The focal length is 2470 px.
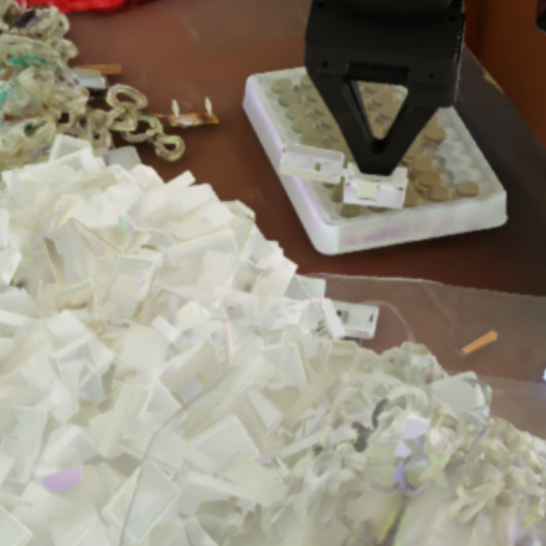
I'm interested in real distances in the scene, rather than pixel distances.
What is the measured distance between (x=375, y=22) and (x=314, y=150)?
100 mm

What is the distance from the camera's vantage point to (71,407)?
96.3cm

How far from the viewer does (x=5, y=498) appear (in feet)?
3.04

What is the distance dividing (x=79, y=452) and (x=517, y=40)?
1173mm

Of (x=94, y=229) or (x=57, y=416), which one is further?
(x=94, y=229)

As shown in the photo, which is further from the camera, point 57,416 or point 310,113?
point 310,113

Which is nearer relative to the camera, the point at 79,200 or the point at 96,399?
the point at 96,399

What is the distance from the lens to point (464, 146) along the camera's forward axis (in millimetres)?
1213

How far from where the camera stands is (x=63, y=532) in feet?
3.04

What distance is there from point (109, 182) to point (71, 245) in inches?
1.92

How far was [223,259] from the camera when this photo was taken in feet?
3.41

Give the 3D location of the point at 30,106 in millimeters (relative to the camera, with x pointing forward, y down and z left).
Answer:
(1223, -82, 120)

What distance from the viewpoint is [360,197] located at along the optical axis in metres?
1.14

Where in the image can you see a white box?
(394, 190)

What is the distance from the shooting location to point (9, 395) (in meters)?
0.94

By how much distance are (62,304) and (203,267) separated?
61mm

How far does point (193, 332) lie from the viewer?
100.5 centimetres

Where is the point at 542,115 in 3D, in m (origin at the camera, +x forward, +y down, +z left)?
(2.036, -0.130, -0.222)
